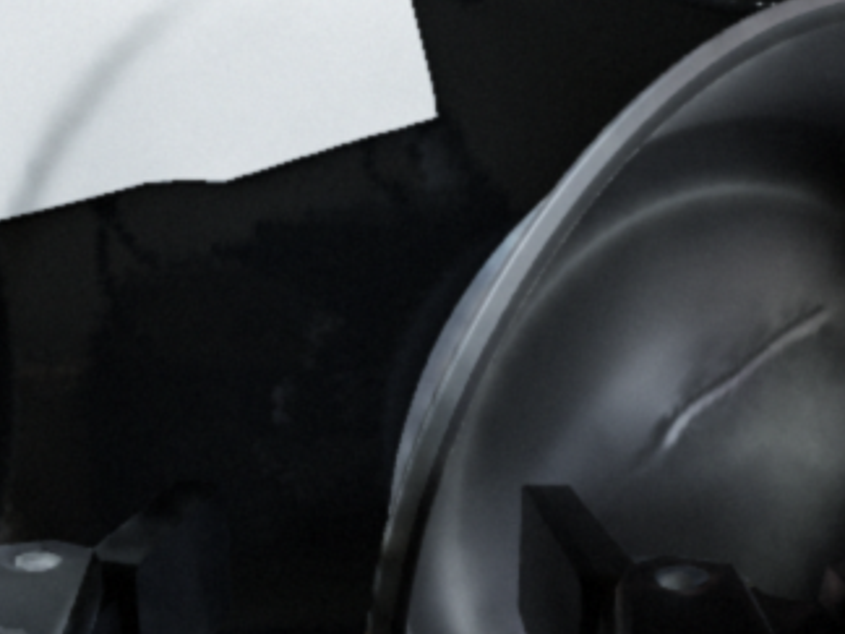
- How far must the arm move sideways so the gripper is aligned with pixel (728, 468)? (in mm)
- Just about 85 millimeters right.
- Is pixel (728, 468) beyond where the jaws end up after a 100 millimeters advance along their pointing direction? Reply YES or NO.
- NO
